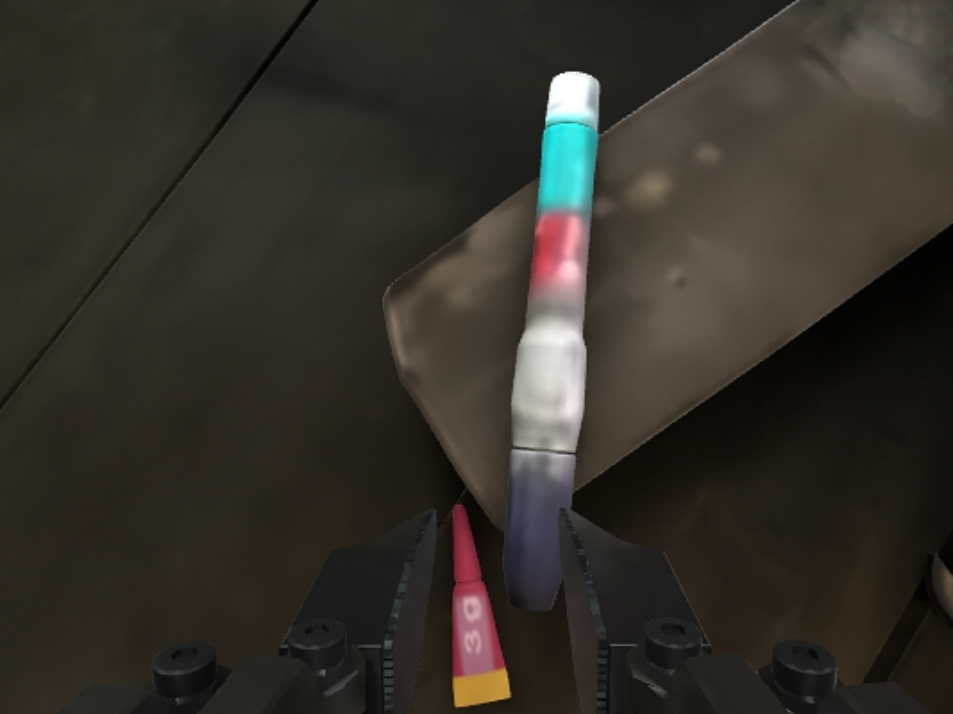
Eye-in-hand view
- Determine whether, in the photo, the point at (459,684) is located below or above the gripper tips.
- Below.
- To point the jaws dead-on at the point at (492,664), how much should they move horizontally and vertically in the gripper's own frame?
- 0.2 cm to the left, then 8.5 cm down.
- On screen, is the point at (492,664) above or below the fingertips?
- Below.
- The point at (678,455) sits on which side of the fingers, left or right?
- Right.
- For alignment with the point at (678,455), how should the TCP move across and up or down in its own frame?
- 6.2 cm to the right, then 2.0 cm down.
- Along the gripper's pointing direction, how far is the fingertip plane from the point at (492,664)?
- About 8.4 cm.
